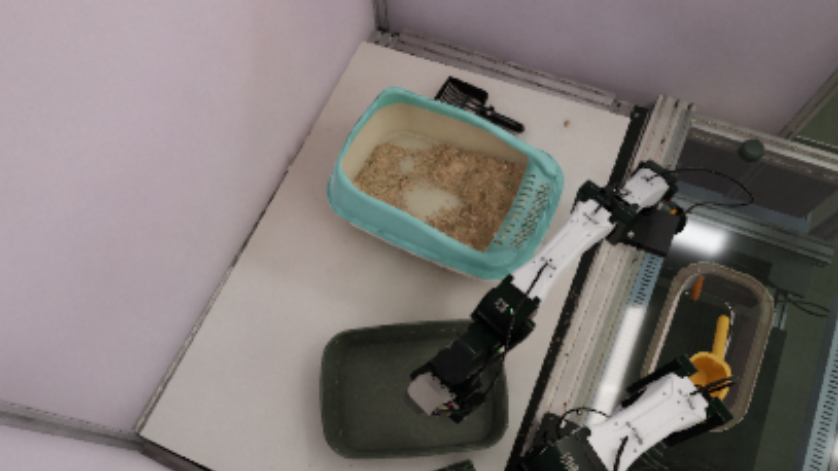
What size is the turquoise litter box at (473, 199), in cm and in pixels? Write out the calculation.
True size ≈ 48.5 cm
Edges: (348, 137), (545, 235)
Apparent size = √((545 - 348)² + (235 - 137)²) = 220 px
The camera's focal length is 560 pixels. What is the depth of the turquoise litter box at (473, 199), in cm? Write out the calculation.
Depth = focal length × true size / apparent size = 560 × 48.5 / 220 = 123.5 cm
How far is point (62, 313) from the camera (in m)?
0.879
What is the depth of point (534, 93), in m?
1.380
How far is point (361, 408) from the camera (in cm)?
114.0
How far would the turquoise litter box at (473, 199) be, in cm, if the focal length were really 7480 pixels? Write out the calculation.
Depth = focal length × true size / apparent size = 7480 × 48.5 / 220 = 1649.0 cm
